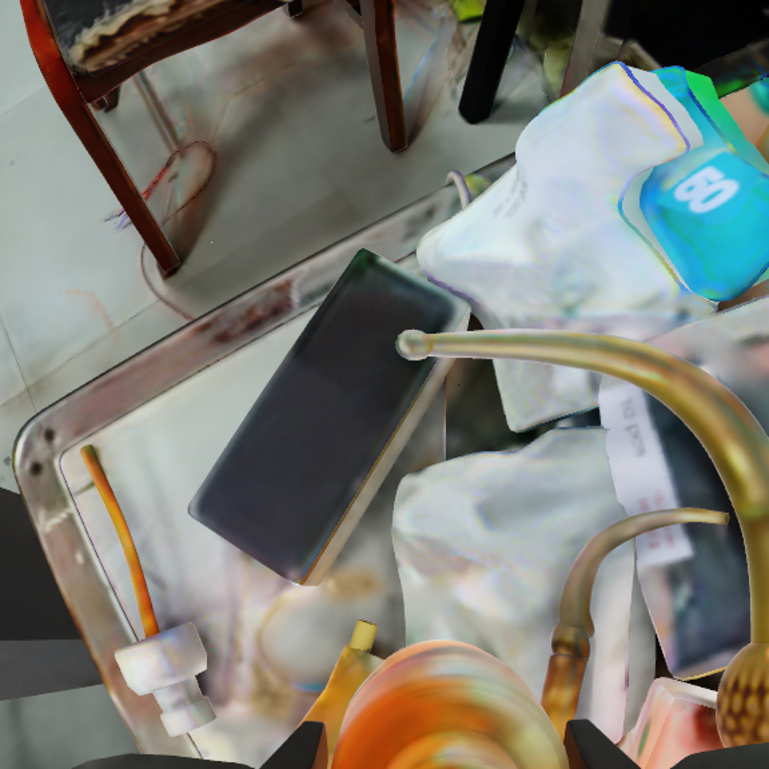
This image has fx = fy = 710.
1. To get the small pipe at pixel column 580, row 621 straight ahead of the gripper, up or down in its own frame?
down
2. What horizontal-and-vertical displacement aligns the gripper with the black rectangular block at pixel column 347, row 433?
left: 31 mm and up: 17 mm
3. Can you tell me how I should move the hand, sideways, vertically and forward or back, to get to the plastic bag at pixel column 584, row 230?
right: 61 mm, up: 92 mm and forward: 171 mm
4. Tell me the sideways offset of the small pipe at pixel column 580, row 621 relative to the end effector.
right: 54 mm
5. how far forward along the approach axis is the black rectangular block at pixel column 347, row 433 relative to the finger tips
148 mm
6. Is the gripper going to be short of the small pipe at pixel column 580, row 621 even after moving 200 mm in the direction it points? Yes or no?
no
